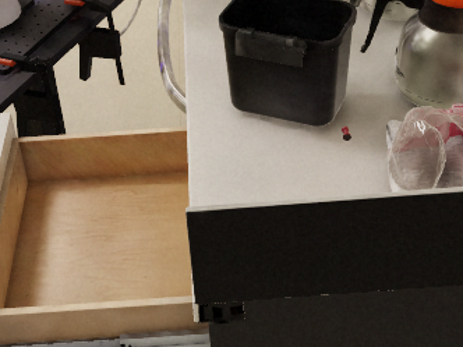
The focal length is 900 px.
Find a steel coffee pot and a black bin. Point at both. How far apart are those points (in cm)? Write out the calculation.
Steel coffee pot: pixel (439, 57), depth ≈ 132.9 cm
Black bin: pixel (300, 70), depth ≈ 131.1 cm
Gap in the image plane ≈ 20.9 cm
Depth gap = 132.9 - 131.1 = 1.8 cm
Total distance = sqrt(gap in the image plane^2 + depth gap^2) = sqrt(20.9^2 + 1.8^2) = 21.0 cm
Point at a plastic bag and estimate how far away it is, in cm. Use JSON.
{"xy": [427, 138], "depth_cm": 112.6}
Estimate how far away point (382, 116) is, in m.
1.388
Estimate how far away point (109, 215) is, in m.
1.484
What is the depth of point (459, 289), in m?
1.106
